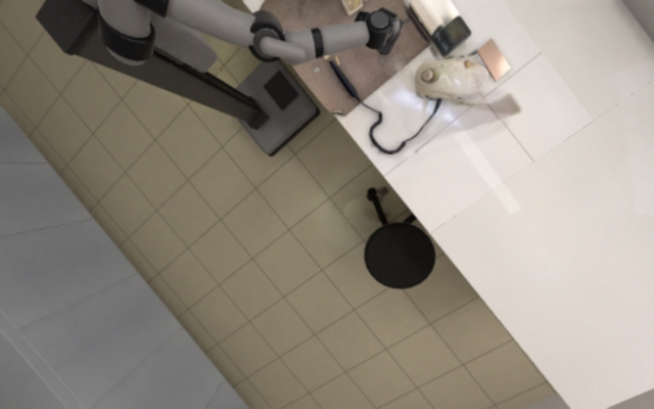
Seen from the camera, the copper-coloured board at 484,53 lies at a depth of 0.778 m.
From the black rotary handpiece at 343,81 to the copper-coloured board at 484,53 it is 0.479 m.
From the lens, point 582,317 is about 0.871 m away.
Of point 104,29 and point 601,392, the shallower in depth is point 104,29.
